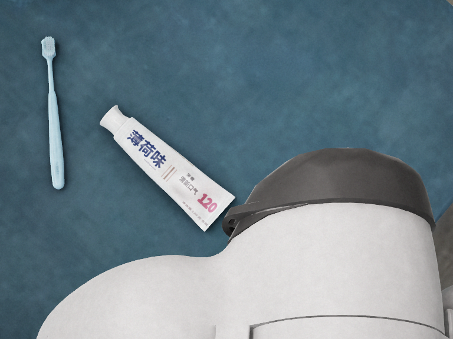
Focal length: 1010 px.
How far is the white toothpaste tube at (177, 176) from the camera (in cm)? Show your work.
True size ≈ 15.7 cm
Opposite edges: (120, 125), (219, 214)
Apparent size = sqrt((219 - 120)^2 + (214 - 125)^2) = 133 px
Distance from the camera = focal length * true size / apparent size = 1010 * 15.7 / 133 = 119.2 cm
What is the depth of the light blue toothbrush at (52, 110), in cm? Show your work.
True size ≈ 18.8 cm
Opposite edges: (47, 36), (59, 189)
Apparent size = sqrt((59 - 47)^2 + (189 - 36)^2) = 153 px
Distance from the camera = focal length * true size / apparent size = 1010 * 18.8 / 153 = 124.1 cm
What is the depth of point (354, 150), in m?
0.568
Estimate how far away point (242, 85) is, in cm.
124.7
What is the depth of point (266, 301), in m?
0.542
